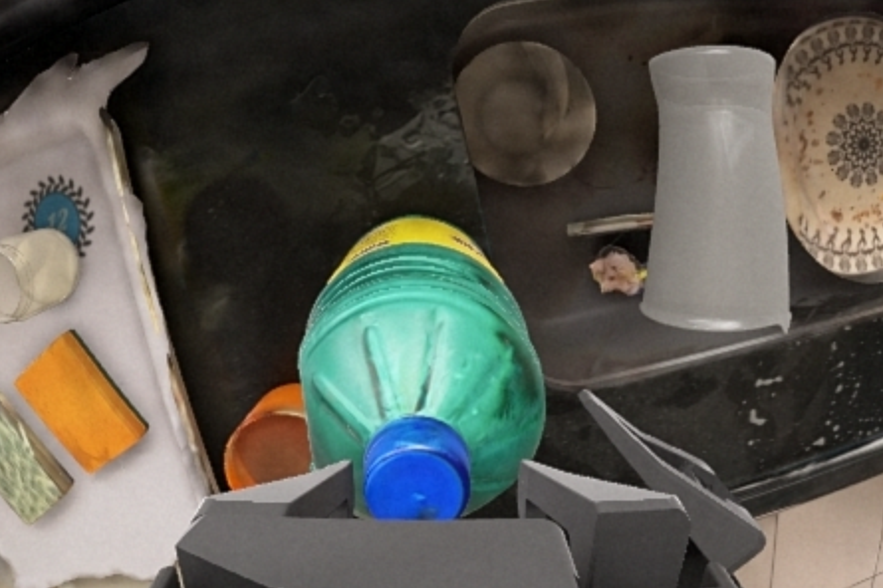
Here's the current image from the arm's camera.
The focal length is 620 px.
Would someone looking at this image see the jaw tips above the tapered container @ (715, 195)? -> No.
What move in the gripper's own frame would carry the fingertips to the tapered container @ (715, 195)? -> 230 mm right, 77 mm up and 305 mm forward from the fingertips.
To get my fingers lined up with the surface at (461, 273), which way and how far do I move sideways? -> Roughly 12 mm right for the surface at (461, 273).
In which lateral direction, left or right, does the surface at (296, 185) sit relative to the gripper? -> Easy: left.
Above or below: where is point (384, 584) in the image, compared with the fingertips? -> In the image, point (384, 584) is below the fingertips.
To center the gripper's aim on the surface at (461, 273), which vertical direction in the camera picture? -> Nudge it up.
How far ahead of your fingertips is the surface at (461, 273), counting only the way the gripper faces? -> Still 93 mm.
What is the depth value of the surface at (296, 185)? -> I'd estimate 428 mm.
